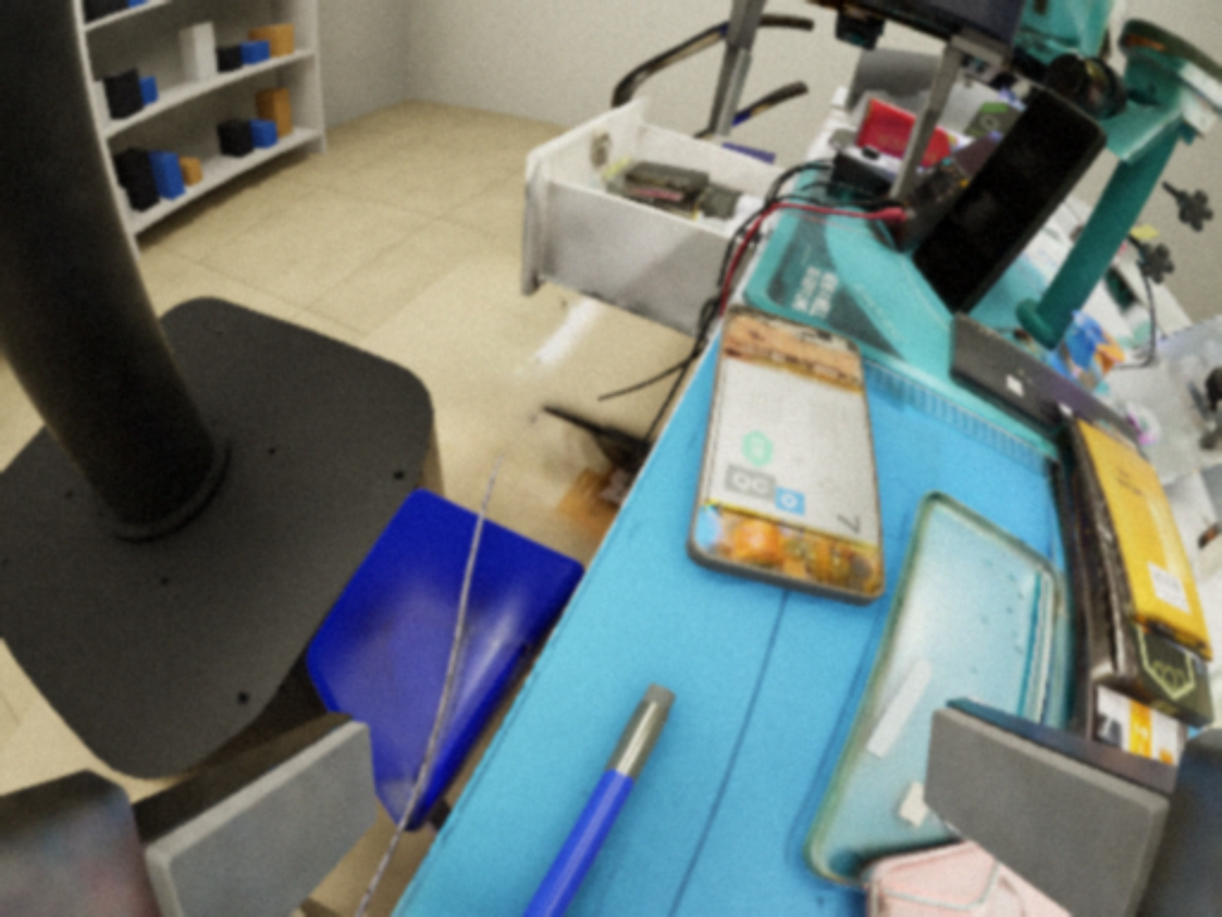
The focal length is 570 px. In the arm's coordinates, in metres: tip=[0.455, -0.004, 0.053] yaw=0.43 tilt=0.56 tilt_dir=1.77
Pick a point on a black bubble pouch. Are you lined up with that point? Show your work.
Black bubble pouch: at (1163, 672)
Spot straight below the gripper: (608, 814)
Offset right in the picture ≈ 0.221 m
Offset up in the picture ≈ 0.012 m
Picture right, in the arm's axes = (cos(yaw), sin(yaw)) = (cos(0.43), sin(0.43)) = (0.909, 0.417)
Picture up, in the arm's axes = (-sin(yaw), cos(yaw)) = (-0.417, 0.909)
Move = offset right · picture right + offset up · picture up = 0.221 · (0.909, 0.417) + 0.012 · (-0.417, 0.909) = (0.196, 0.103) m
Target = tip + move = (0.455, -0.004) + (0.196, 0.103) = (0.651, 0.099) m
Distance to move = √(0.196² + 0.103²) = 0.221 m
Lined up (within 0.02 m)? 0.221 ≥ 0.02, so no
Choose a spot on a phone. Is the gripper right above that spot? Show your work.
Phone: at (795, 526)
Spot straight below the gripper: (608, 814)
Offset right in the picture ≈ 0.063 m
Offset up in the picture ≈ 0.090 m
Picture right, in the arm's axes = (cos(yaw), sin(yaw)) = (cos(0.43), sin(0.43)) = (0.909, 0.417)
Picture up, in the arm's axes = (-sin(yaw), cos(yaw)) = (-0.417, 0.909)
Move = offset right · picture right + offset up · picture up = 0.063 · (0.909, 0.417) + 0.090 · (-0.417, 0.909) = (0.020, 0.108) m
Target = tip + move = (0.455, -0.004) + (0.020, 0.108) = (0.475, 0.104) m
Distance to move = √(0.020² + 0.108²) = 0.110 m
Lined up (within 0.02 m)? 0.110 ≥ 0.02, so no
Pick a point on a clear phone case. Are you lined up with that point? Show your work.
Clear phone case: at (955, 564)
Spot straight below the gripper: (608, 814)
Offset right in the picture ≈ 0.137 m
Offset up in the picture ≈ 0.080 m
Picture right, in the arm's axes = (cos(yaw), sin(yaw)) = (cos(0.43), sin(0.43)) = (0.909, 0.417)
Picture up, in the arm's axes = (-sin(yaw), cos(yaw)) = (-0.417, 0.909)
Move = offset right · picture right + offset up · picture up = 0.137 · (0.909, 0.417) + 0.080 · (-0.417, 0.909) = (0.091, 0.130) m
Target = tip + move = (0.455, -0.004) + (0.091, 0.130) = (0.546, 0.126) m
Distance to move = √(0.091² + 0.130²) = 0.159 m
Lined up (within 0.02 m)? 0.159 ≥ 0.02, so no
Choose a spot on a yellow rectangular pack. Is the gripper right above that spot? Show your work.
Yellow rectangular pack: at (1111, 459)
Spot straight below the gripper: (608, 814)
Offset right in the picture ≈ 0.263 m
Offset up in the picture ≈ 0.127 m
Picture right, in the arm's axes = (cos(yaw), sin(yaw)) = (cos(0.43), sin(0.43)) = (0.909, 0.417)
Picture up, in the arm's axes = (-sin(yaw), cos(yaw)) = (-0.417, 0.909)
Move = offset right · picture right + offset up · picture up = 0.263 · (0.909, 0.417) + 0.127 · (-0.417, 0.909) = (0.186, 0.225) m
Target = tip + move = (0.455, -0.004) + (0.186, 0.225) = (0.641, 0.221) m
Distance to move = √(0.186² + 0.225²) = 0.292 m
Lined up (within 0.02 m)? 0.292 ≥ 0.02, so no
